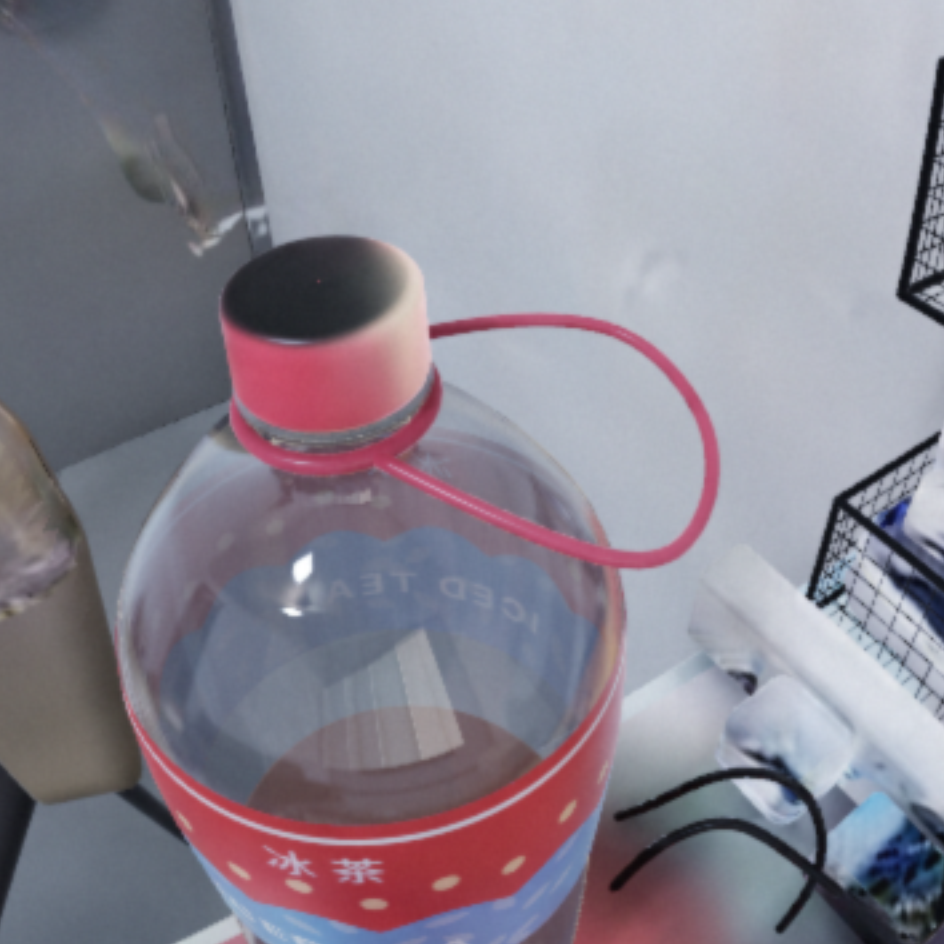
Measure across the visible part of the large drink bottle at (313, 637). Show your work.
True size ≈ 10.0 cm
Edges: (123, 577), (618, 735)
Apparent size = sqrt((618 - 123)^2 + (735 - 577)^2) = 520 px
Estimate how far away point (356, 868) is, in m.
0.170
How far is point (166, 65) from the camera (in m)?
1.316
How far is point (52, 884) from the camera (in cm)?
115.4
